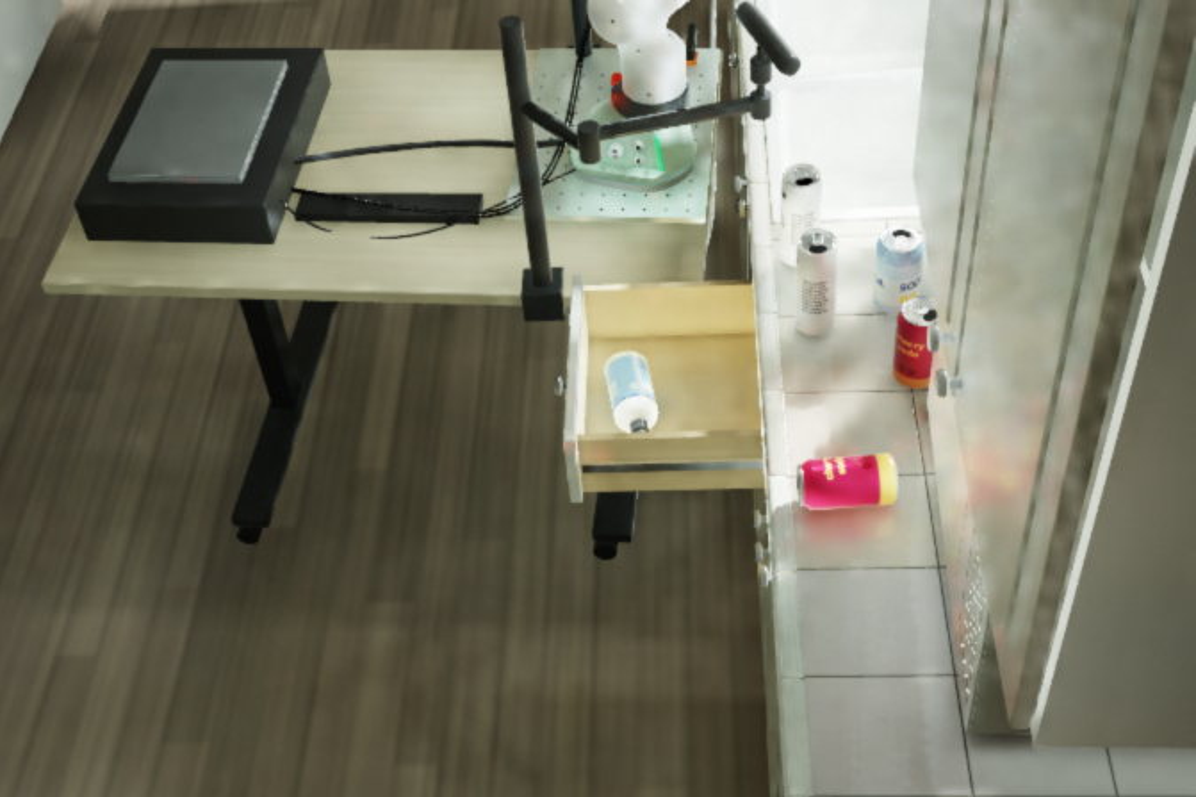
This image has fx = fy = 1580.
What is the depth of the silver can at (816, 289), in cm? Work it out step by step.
True span ≈ 15.8 cm
Edge pixels: (816, 228), (816, 334)
Apparent span = 334 - 228 = 106 px
Depth = focal length · true span / apparent span = 1580 · 15.8 / 106 = 235.5 cm
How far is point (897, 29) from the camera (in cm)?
308.4
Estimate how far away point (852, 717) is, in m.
1.84
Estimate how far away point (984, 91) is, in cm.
141.0
